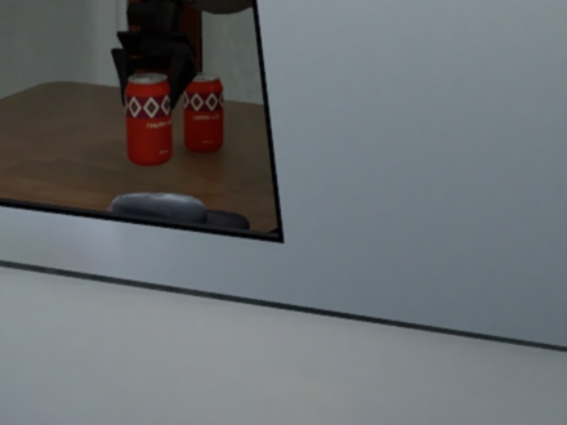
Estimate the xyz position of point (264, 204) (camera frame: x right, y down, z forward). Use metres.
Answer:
(-0.028, -0.013, 4.875)

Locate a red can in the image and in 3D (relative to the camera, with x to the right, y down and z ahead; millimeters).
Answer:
(150,107), at (-186, -146, 4457)

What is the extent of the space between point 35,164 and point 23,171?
50 mm

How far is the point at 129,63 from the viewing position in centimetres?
451.9

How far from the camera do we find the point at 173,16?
4520mm

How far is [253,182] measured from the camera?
16.400ft

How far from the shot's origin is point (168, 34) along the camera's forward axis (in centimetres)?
449.2

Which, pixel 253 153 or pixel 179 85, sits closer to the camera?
pixel 179 85

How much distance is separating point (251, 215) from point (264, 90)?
3.266 feet

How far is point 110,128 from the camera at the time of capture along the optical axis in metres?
5.336

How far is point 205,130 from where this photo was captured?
5157mm

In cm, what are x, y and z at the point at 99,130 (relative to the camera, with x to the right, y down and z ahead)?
(-30.5, -13.6, 531.9)

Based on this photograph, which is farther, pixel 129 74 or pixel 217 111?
pixel 217 111

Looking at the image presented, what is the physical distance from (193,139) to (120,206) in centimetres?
114.5

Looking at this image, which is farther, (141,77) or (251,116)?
(251,116)

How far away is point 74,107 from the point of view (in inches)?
215.60

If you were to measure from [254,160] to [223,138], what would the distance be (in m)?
0.087

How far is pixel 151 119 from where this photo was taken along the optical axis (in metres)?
4.462
